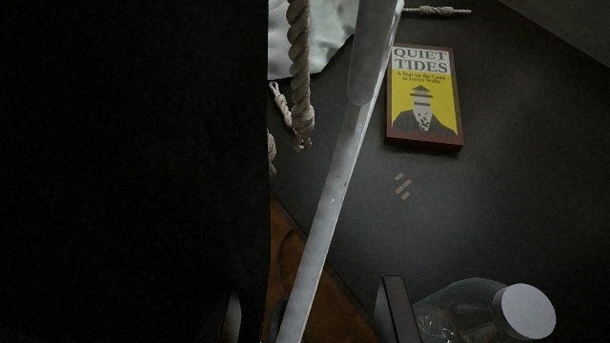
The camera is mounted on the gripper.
1. How far is the twisted rope at (301, 62) from my fingertips? Roughly is fine.
11 cm
2. closest to fingertips? the spot at (456, 157) / the spot at (360, 239)
the spot at (360, 239)
3. What's the distance between the gripper's fingertips and the spot at (342, 108)? Roughly is fine.
44 cm
